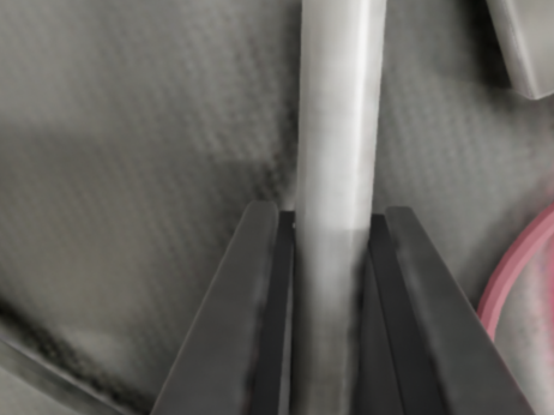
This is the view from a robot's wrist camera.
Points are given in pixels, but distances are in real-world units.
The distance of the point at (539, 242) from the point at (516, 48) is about 0.03 m.
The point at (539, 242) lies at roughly 0.10 m from the camera.
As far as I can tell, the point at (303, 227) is 0.08 m from the camera.
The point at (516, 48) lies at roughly 0.08 m from the camera.
